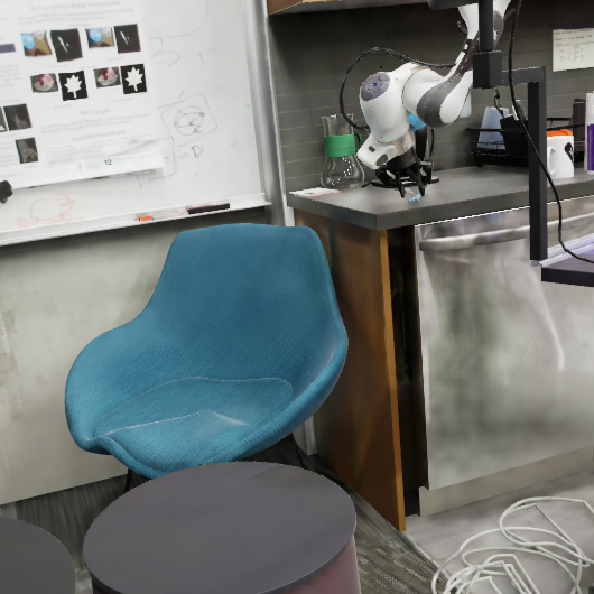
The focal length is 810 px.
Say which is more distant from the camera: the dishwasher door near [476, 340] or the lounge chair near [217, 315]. lounge chair
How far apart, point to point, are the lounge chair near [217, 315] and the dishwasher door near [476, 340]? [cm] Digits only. 76
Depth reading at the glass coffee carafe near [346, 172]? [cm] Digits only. 239
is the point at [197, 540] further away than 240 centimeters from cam no
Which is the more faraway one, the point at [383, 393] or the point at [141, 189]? point at [141, 189]
